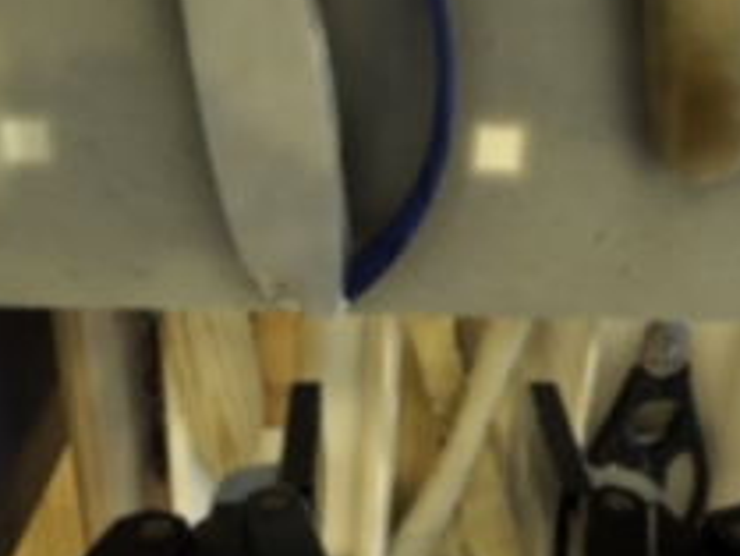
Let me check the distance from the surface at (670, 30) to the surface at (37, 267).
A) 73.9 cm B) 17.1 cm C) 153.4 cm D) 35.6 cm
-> B)
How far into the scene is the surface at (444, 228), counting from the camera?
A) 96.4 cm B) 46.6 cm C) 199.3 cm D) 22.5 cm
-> D)
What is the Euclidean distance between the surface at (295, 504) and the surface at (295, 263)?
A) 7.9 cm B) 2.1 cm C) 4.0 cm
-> A)
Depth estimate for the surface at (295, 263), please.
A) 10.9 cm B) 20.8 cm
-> B)
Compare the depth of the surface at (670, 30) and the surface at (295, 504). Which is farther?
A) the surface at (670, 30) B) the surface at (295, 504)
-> A)
